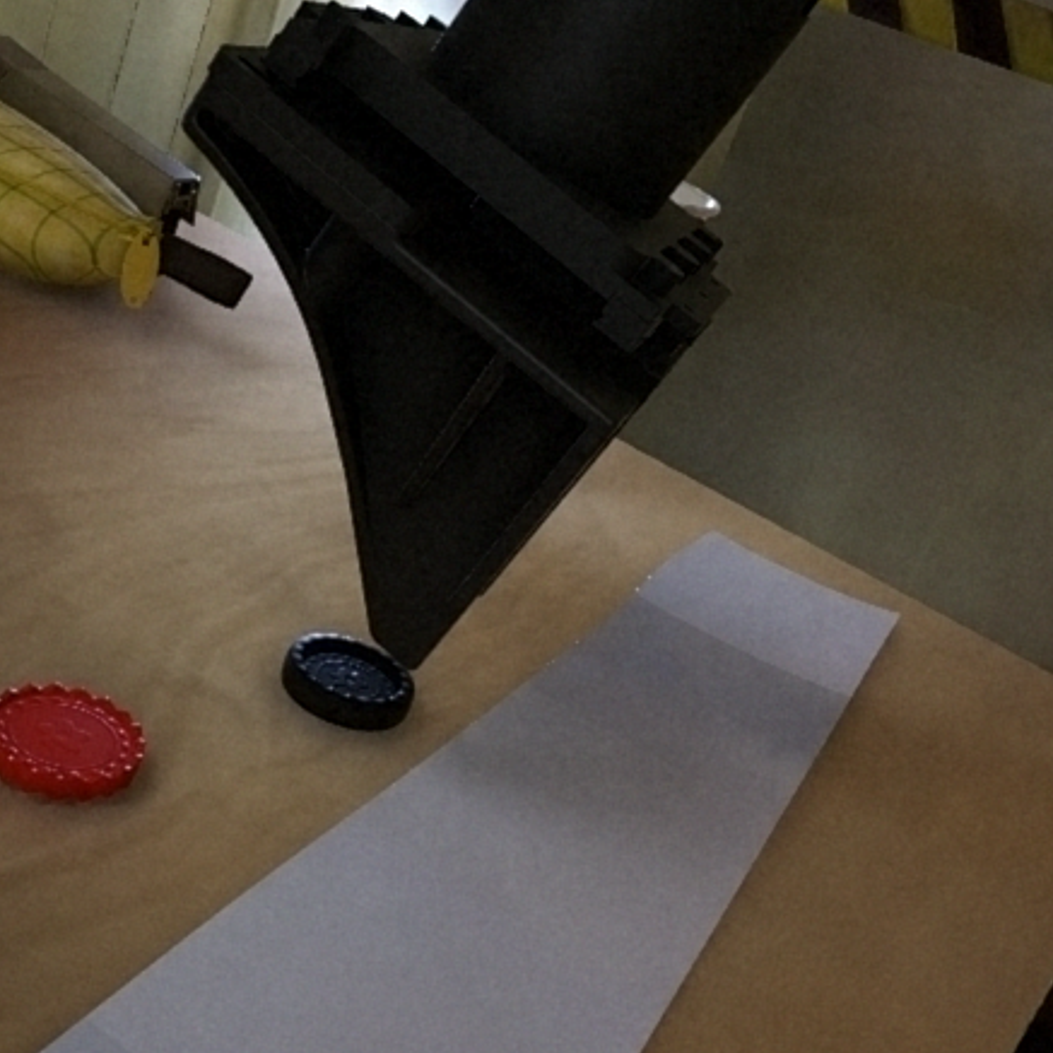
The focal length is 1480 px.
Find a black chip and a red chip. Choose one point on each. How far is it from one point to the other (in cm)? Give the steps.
Black chip: at (357, 695), depth ≈ 34.2 cm
Red chip: at (56, 745), depth ≈ 28.6 cm
Difference in the image plane ≈ 5.5 cm
Depth difference = 34.2 − 28.6 = 5.6 cm
Distance = √(difference in the image plane² + depth difference²) = √(5.5² + 5.6²) = 7.8 cm
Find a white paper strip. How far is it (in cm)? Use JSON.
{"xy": [642, 738], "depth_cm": 37.7}
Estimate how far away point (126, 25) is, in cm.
124.1
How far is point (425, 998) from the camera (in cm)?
26.0
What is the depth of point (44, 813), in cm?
27.4
